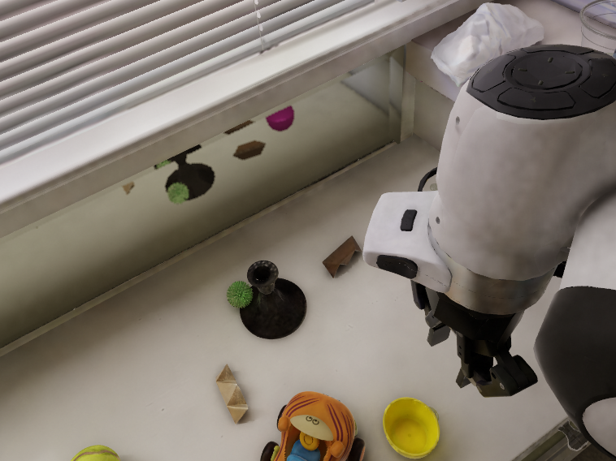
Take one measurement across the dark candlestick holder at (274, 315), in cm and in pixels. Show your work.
Actual span ~ 9.1 cm
Opposite edges: (267, 339), (279, 278)
Span in pixels = sqrt((279 - 267)**2 + (339 - 278)**2) = 62 px
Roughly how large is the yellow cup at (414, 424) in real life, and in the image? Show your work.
Actual span ~ 5.9 cm
Opposite edges: (389, 443), (432, 411)
Span in pixels = sqrt((432 - 389)**2 + (443 - 411)**2) = 54 px
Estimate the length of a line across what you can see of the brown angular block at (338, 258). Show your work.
Actual span ~ 6.1 cm
Opposite edges: (327, 270), (356, 242)
Span in pixels = sqrt((356 - 327)**2 + (270 - 242)**2) = 40 px
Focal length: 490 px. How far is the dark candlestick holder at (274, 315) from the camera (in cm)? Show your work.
Distance = focal length * actual span / span in pixels = 490 * 9.1 / 62 = 71.9 cm
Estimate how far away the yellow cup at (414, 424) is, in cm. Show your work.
Distance = focal length * actual span / span in pixels = 490 * 5.9 / 54 = 53.5 cm
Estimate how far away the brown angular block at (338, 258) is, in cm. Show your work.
Distance = focal length * actual span / span in pixels = 490 * 6.1 / 40 = 74.7 cm
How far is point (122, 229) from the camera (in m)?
0.688
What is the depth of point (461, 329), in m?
0.388
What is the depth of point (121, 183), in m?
0.642
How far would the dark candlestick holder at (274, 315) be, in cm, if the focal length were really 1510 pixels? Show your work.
Distance = focal length * actual span / span in pixels = 1510 * 9.1 / 62 = 221.6 cm
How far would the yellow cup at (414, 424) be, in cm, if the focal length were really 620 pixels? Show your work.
Distance = focal length * actual span / span in pixels = 620 * 5.9 / 54 = 67.7 cm
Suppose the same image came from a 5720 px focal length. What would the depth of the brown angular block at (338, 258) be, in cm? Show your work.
Distance = focal length * actual span / span in pixels = 5720 * 6.1 / 40 = 872.3 cm
